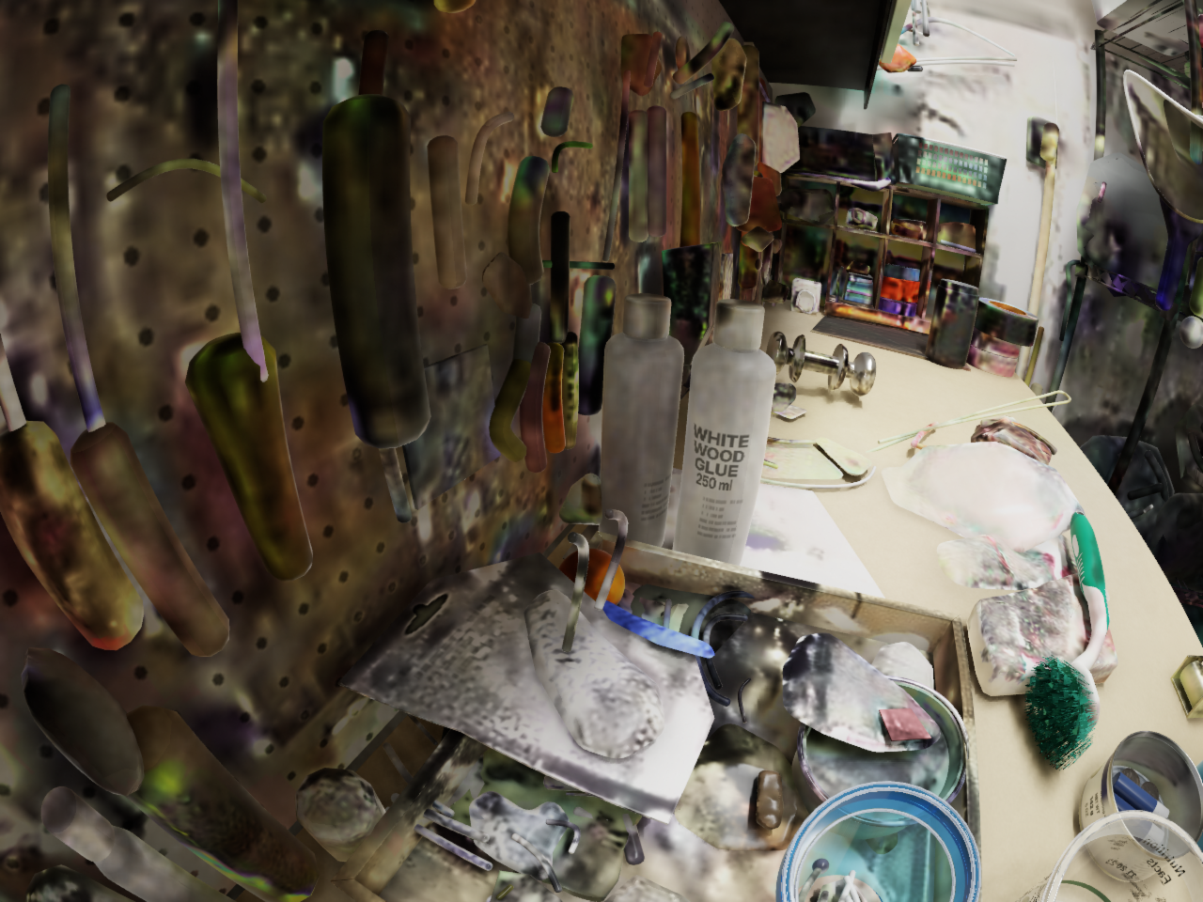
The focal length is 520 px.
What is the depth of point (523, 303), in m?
0.280
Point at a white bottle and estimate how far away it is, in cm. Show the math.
Position in the image: (732, 433)
Opposite edges: (684, 448), (764, 459)
Size in pixels = √((764 − 684)² + (459 − 448)²) = 81 px
True size ≈ 5.0 cm
Depth = focal length × true size ÷ size in pixels = 520 × 5.0 ÷ 81 = 32.1 cm
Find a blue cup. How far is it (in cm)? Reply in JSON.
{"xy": [910, 864], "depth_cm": 13.3}
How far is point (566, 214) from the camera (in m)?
0.296
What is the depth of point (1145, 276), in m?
0.623
